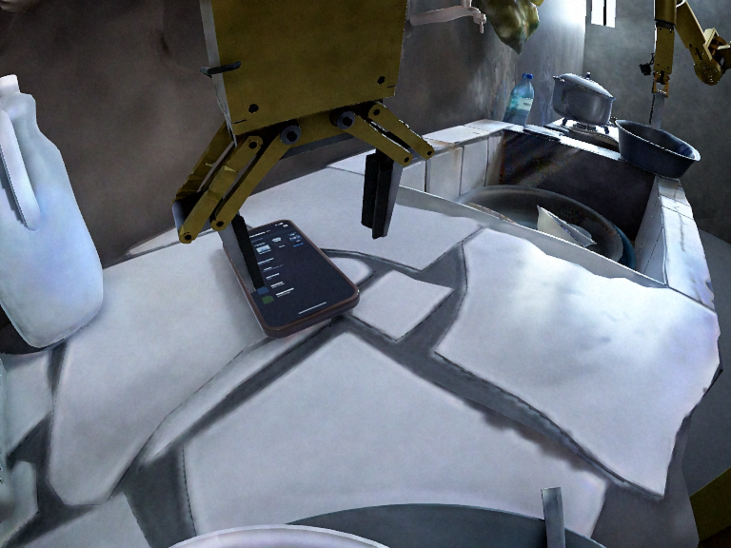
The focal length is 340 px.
From the camera's point of view, is the spoon located at column 551, row 519 more than 30 cm away? -> No.
If you measured straight from the spoon located at column 551, row 519 to the large pot located at column 587, row 100 with a ruler, what would you get? Answer in cm. Digits only. -> 126.0
Checking: how far is the large pot located at column 587, row 100 from my camera right now? Answer in cm. Digits only. -> 90.2
As seen in the photo, which lies farther from the camera: the spot at pixel column 211, row 113 or the spot at pixel column 430, row 74? -> spot at pixel column 430, row 74
How far back from the lens is the spot at pixel column 372, row 15? Answer in cm. Digits only. -> 11.5
At what distance from the camera does the spot at pixel column 208, row 123 appear? Answer in cm. Digits only. -> 39.4
